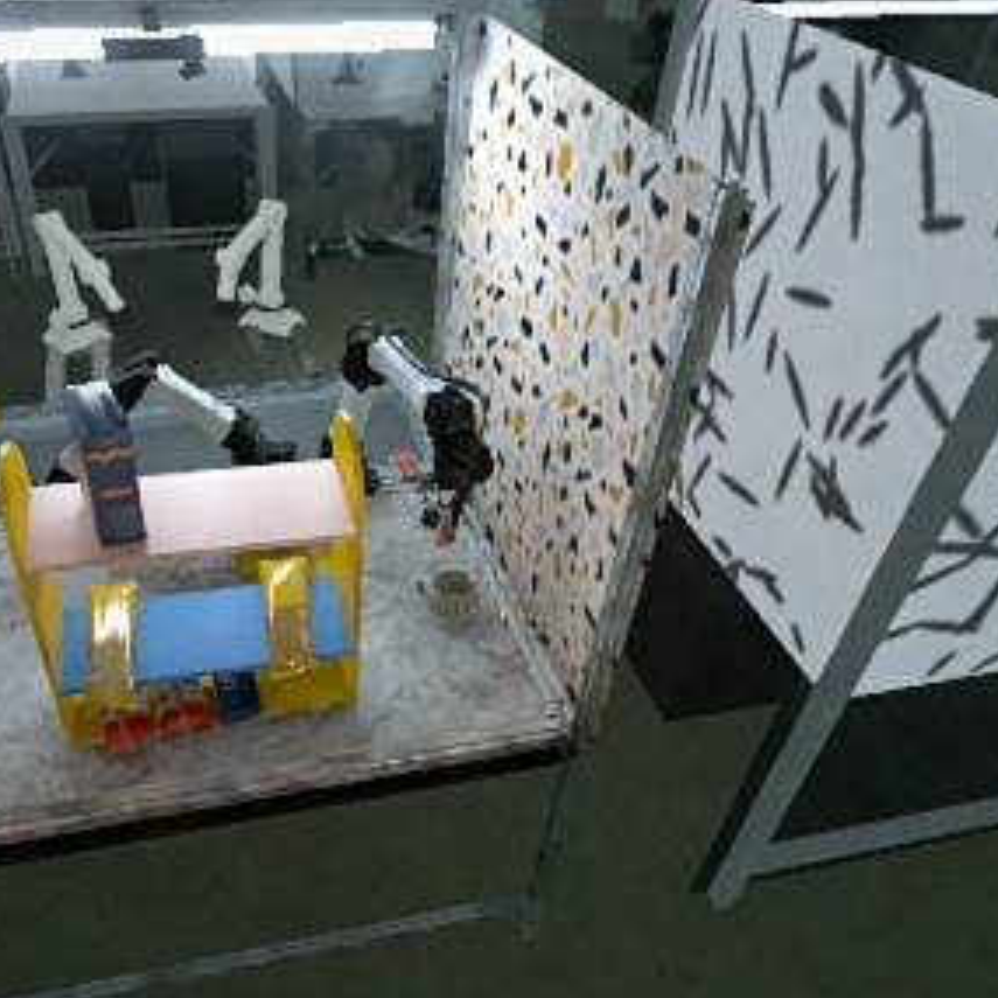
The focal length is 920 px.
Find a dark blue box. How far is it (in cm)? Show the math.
Pixel: (103, 421)
Opposite edges: (90, 386), (124, 546)
Span in the image = √((124 - 90)² + (546 - 386)²) = 164 px
Real span ≈ 23.4 cm
Depth = focal length · real span / span in the image = 920 · 23.4 / 164 = 131.3 cm
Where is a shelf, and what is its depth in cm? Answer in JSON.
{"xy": [316, 506], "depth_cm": 145.5}
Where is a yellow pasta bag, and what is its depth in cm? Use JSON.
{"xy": [117, 621], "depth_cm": 158.2}
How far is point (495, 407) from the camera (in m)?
1.98
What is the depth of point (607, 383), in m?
1.46
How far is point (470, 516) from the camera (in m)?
2.17
